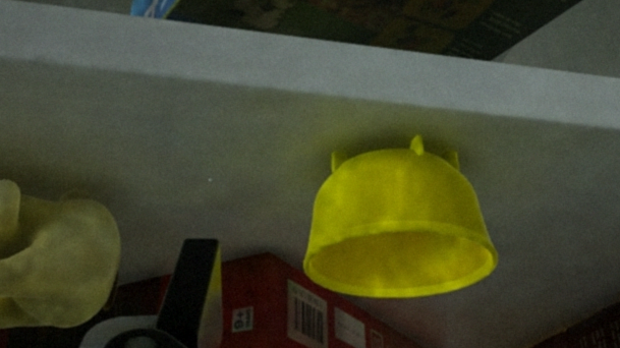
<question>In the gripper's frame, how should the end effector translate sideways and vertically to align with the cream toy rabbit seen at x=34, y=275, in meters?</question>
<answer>The alignment correction needed for the cream toy rabbit seen at x=34, y=275 in the end effector's frame is 0.106 meters to the left and 0.034 meters down.</answer>
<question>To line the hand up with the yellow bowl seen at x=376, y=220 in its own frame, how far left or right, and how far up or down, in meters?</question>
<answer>The sideways and vertical offset from the gripper's axis to the yellow bowl seen at x=376, y=220 is 0.004 meters to the left and 0.012 meters down.</answer>
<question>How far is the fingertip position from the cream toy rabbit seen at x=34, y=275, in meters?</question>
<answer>The cream toy rabbit seen at x=34, y=275 is 0.123 meters away.</answer>
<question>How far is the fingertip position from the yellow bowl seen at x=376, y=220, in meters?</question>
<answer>The yellow bowl seen at x=376, y=220 is 0.048 meters away.</answer>
